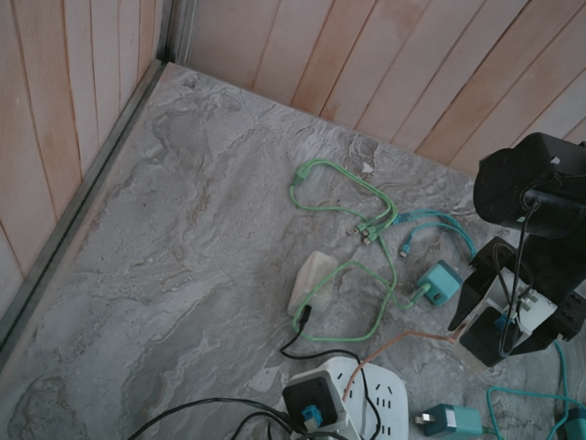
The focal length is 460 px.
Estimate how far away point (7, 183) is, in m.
0.377
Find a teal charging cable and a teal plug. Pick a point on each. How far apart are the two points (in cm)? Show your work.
Teal charging cable: at (566, 404), depth ≈ 55.9 cm
Teal plug: at (432, 285), depth ≈ 57.7 cm
Gap in the image plane ≈ 21.0 cm
Depth gap = 57.7 - 55.9 = 1.8 cm
Straight-line distance = sqrt(gap in the image plane^2 + depth gap^2) = sqrt(21.0^2 + 1.8^2) = 21.1 cm
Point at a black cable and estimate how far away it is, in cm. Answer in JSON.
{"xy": [347, 352], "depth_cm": 47.6}
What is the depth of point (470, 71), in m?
0.709
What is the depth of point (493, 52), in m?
0.683
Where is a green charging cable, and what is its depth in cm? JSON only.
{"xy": [298, 175], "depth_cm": 62.5}
